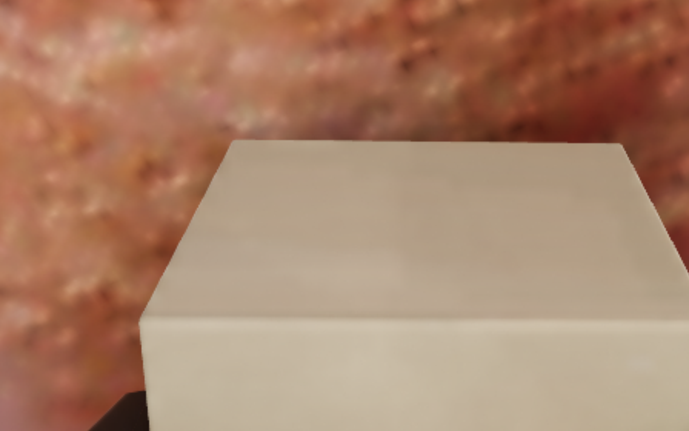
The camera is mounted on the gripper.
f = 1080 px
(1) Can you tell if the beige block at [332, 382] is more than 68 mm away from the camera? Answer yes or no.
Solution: yes
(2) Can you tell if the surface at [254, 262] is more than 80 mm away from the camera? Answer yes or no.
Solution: yes
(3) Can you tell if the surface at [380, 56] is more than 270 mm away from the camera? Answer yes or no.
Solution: no
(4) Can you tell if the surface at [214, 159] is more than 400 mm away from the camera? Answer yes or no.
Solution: no
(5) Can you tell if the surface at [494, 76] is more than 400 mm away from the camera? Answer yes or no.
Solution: no
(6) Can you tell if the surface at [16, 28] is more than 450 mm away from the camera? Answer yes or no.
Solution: no
